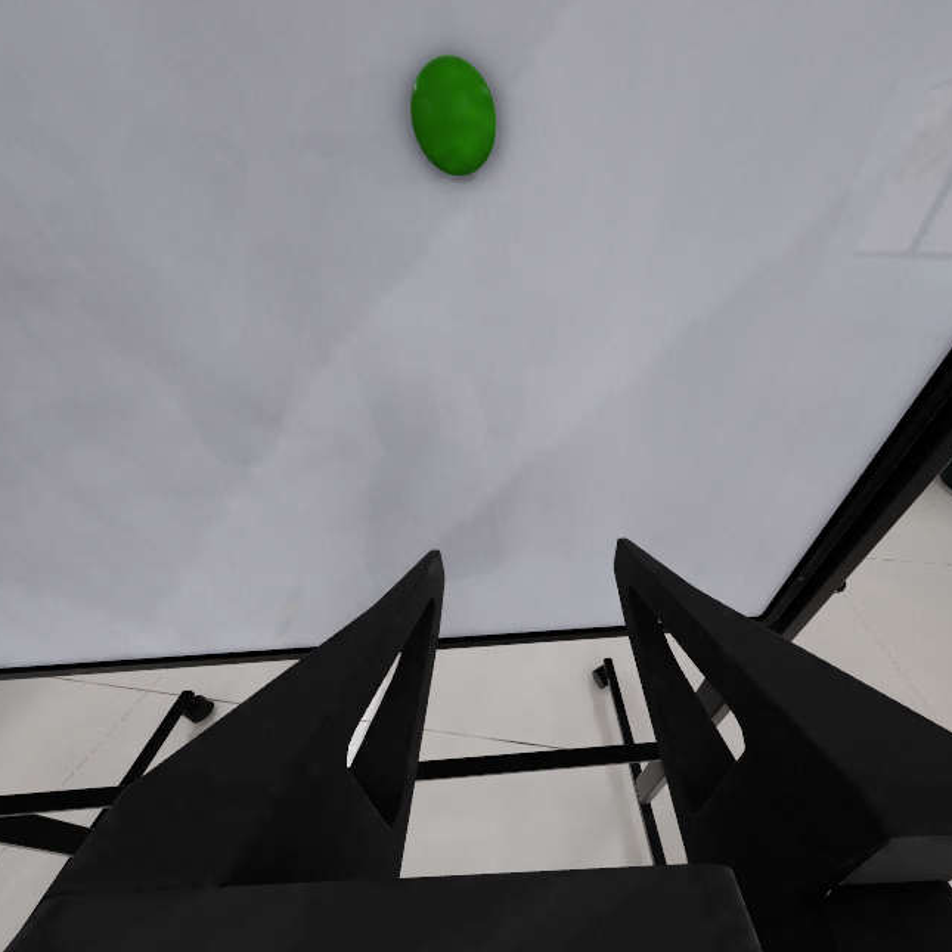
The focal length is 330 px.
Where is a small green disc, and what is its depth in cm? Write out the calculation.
Location: (437, 121)
Edge pixels: (410, 115), (495, 115)
Size in the image = 495 - 410 = 85 px
True size ~ 3.0 cm
Distance = focal length * true size / size in the image = 330 * 3.0 / 85 = 11.6 cm
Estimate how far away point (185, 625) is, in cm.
29.0
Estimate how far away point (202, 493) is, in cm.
21.2
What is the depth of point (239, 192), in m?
0.131
